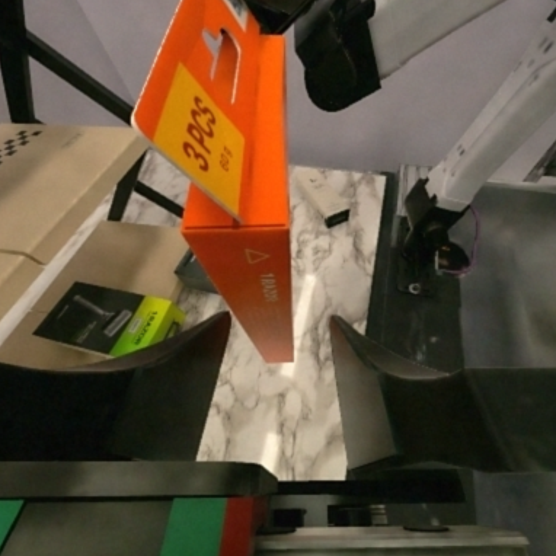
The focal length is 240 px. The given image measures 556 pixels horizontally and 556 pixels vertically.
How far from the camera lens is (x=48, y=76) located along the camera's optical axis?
0.595 metres

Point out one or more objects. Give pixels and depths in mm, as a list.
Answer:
- orange shaving razor box (240, 246): 62 mm

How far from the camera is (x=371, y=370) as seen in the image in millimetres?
68

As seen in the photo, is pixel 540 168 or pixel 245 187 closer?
pixel 245 187

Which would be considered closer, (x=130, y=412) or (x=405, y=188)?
(x=130, y=412)

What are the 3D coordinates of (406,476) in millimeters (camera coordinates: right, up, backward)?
(37, -56, -61)

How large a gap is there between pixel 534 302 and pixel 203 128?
1.925ft

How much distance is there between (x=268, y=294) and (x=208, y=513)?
64mm

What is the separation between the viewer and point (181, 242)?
0.550 m

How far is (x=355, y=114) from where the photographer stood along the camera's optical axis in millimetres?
590

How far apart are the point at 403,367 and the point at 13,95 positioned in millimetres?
604

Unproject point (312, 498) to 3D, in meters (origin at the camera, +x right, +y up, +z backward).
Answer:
(0.010, -0.058, -0.060)

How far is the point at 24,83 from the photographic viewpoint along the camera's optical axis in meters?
0.398

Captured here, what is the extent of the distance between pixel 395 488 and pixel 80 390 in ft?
0.256

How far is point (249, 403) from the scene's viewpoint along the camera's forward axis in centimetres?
37.7

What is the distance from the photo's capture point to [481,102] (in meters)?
0.483

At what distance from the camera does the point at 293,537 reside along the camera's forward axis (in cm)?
2.6

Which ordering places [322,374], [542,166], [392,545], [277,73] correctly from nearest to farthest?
[392,545], [277,73], [322,374], [542,166]
